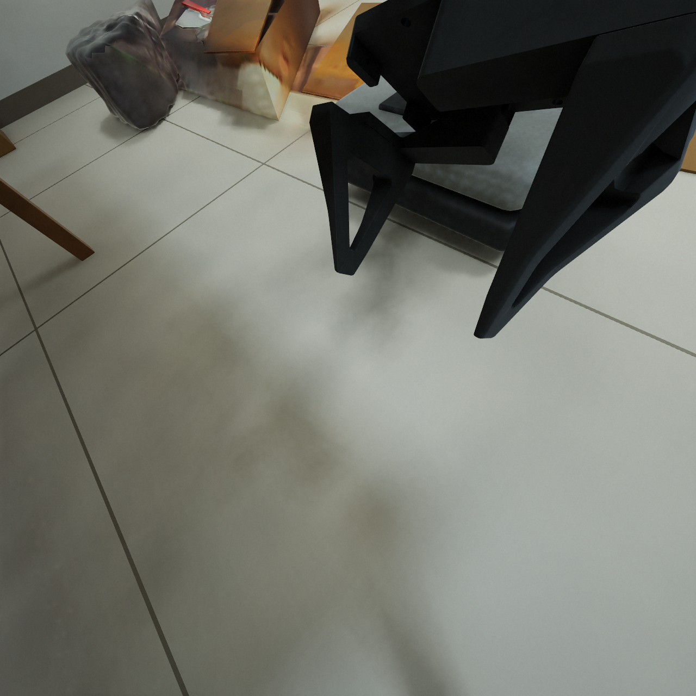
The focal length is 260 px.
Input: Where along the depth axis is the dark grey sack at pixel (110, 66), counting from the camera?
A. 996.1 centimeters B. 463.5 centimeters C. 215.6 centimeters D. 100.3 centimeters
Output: D
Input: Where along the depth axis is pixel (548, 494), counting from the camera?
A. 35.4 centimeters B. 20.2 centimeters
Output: A
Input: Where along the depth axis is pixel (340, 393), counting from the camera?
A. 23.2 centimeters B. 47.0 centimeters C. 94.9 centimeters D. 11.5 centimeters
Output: B
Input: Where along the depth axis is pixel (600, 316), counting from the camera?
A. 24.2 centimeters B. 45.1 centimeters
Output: B
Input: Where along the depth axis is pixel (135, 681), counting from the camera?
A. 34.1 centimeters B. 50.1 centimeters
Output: A
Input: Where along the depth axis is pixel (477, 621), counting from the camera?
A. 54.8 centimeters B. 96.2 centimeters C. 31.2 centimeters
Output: C
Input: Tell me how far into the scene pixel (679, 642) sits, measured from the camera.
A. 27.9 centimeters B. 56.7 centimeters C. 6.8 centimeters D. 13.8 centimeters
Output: A
